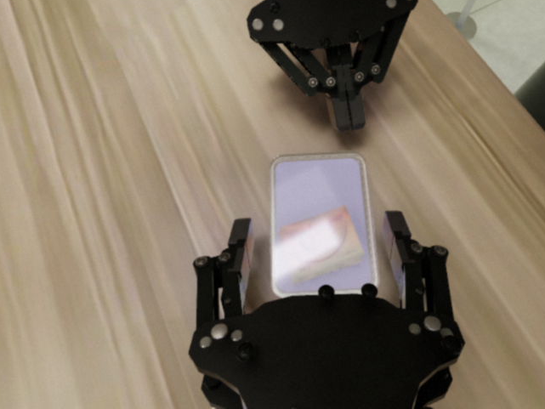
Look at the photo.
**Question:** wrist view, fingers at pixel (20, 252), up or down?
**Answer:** Down.

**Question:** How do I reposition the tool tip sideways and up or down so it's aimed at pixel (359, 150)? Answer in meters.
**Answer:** Right by 0.029 m and up by 0.010 m.

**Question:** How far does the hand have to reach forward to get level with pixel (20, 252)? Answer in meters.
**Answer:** 0.016 m.

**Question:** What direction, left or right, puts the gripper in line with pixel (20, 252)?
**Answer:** Left.

